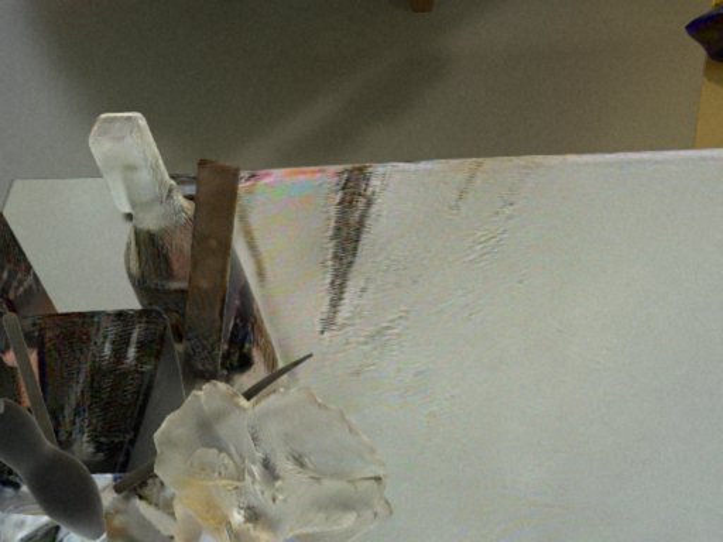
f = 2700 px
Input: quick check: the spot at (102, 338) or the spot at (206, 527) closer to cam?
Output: The spot at (206, 527).
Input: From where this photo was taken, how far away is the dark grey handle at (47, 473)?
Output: 121 cm.
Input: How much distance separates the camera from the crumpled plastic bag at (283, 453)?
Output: 124 cm.
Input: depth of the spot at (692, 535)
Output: 143 cm.
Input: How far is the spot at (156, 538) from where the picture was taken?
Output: 135 cm.
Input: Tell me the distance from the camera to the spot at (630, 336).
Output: 154 cm.
